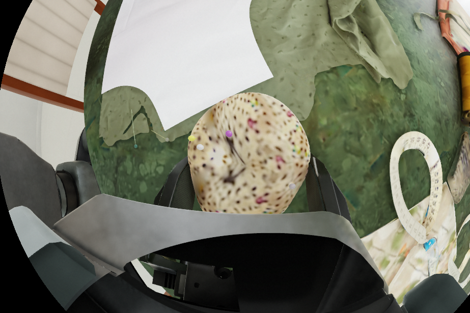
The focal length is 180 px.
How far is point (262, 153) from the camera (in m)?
0.100
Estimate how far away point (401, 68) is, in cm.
15.9
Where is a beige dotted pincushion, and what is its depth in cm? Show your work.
Position in the image: (228, 159)
Edge pixels: (188, 153), (310, 153)
Apparent span = 310 - 188 = 122 px
Real span ≈ 7.4 cm
Distance from the camera = focal length * real span / apparent span = 180 * 7.4 / 122 = 10.9 cm
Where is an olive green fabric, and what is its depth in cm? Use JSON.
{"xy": [288, 11], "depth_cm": 17.5}
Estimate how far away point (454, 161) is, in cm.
14.6
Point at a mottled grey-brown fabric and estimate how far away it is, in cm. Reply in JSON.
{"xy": [457, 183], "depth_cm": 13.4}
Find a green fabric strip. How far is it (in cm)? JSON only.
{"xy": [417, 20], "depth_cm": 17.4}
